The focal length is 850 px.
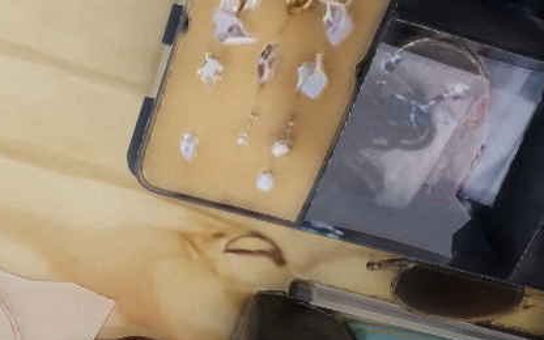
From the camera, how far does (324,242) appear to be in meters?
0.332

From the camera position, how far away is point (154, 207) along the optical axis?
0.317m

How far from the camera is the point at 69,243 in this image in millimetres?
321

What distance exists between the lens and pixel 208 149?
25.1 cm

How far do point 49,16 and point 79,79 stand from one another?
2.4 cm

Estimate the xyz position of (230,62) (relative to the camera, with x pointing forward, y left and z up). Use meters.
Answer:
(0.238, 0.012, 0.030)

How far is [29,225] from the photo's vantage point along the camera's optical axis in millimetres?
315

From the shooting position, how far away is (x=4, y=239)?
0.317m

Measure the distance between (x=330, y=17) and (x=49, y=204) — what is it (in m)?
0.138

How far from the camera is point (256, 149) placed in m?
0.252

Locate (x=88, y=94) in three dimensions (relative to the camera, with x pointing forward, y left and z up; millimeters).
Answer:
(292, 64, 26)

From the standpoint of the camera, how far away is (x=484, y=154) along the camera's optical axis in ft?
0.944

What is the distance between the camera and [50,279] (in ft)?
1.076

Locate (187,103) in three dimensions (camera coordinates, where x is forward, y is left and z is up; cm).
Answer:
(24.3, 2.5, 1.9)
